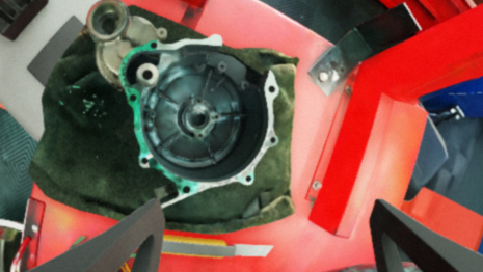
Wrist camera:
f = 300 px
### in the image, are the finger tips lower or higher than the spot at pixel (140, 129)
In the image, the finger tips appear lower than the spot at pixel (140, 129).

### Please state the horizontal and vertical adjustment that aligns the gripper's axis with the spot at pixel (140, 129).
In the gripper frame, pointing the fingers straight at the spot at pixel (140, 129) calls for a shift of 0.120 metres to the left and 0.042 metres down.

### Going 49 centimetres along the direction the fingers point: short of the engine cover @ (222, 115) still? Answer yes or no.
No

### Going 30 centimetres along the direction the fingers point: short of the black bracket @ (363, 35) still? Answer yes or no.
Yes

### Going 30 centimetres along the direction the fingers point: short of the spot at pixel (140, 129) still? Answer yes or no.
No

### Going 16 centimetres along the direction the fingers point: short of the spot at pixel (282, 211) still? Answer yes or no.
Yes

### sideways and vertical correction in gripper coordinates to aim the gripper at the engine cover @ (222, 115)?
Shift 0.051 metres to the left and 0.072 metres down.

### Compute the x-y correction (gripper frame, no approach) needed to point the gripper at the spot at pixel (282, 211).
The sideways and vertical offset from the gripper's axis to the spot at pixel (282, 211) is 0.026 metres to the right and 0.210 metres down.

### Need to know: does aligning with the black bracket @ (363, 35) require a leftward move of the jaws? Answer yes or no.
No

